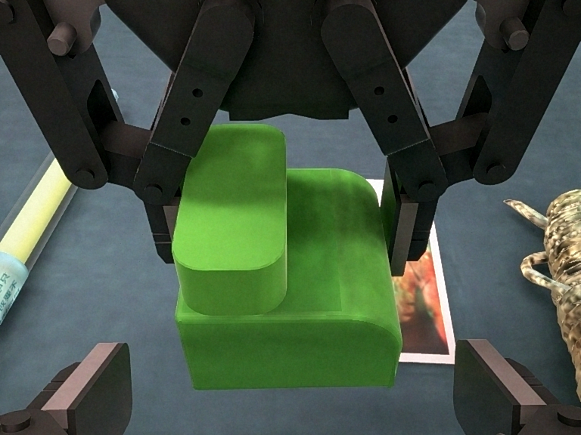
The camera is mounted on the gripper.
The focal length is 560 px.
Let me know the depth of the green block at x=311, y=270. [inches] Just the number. 6.2
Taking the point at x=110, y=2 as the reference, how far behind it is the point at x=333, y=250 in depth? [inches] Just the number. 1.6
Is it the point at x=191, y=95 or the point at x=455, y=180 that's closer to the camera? point at x=191, y=95
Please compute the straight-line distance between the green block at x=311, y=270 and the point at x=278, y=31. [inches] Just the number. 2.6
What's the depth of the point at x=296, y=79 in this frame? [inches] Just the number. 5.4
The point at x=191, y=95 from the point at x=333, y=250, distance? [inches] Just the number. 2.4
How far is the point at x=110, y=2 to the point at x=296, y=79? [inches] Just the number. 1.8
